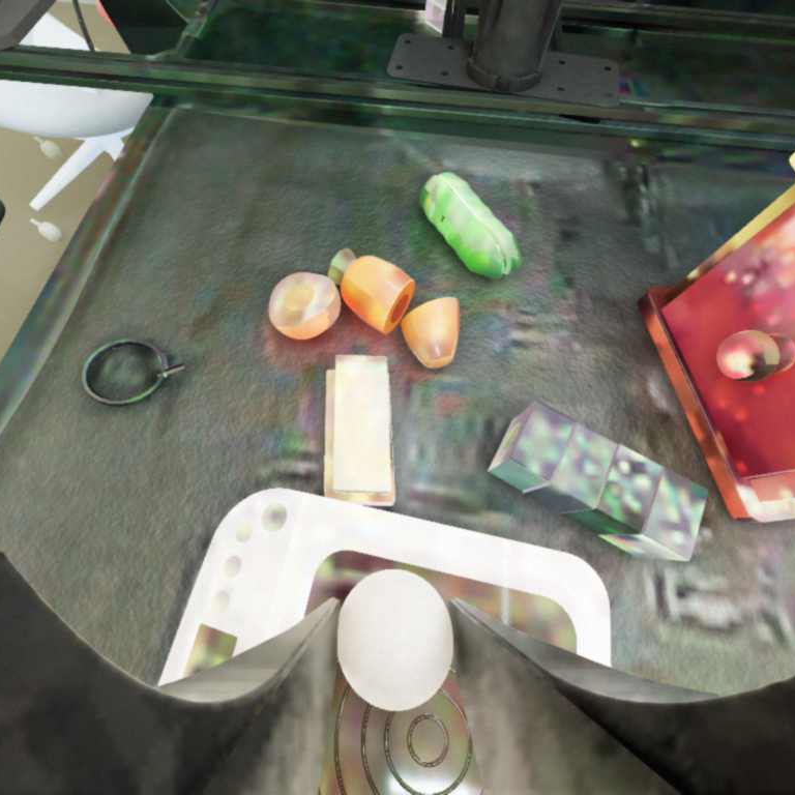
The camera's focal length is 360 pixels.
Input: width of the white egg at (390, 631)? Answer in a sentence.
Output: The white egg at (390, 631) has a width of 3.2cm.
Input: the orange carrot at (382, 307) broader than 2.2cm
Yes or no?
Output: yes
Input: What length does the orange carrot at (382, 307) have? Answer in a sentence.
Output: A ruler laid along the orange carrot at (382, 307) would read about 5.6cm.
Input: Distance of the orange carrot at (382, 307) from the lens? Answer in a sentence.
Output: Along the camera's viewing axis, the orange carrot at (382, 307) is 21.2cm out.
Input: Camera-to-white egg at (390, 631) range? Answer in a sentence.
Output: The scene depth at the white egg at (390, 631) is 9.2cm.
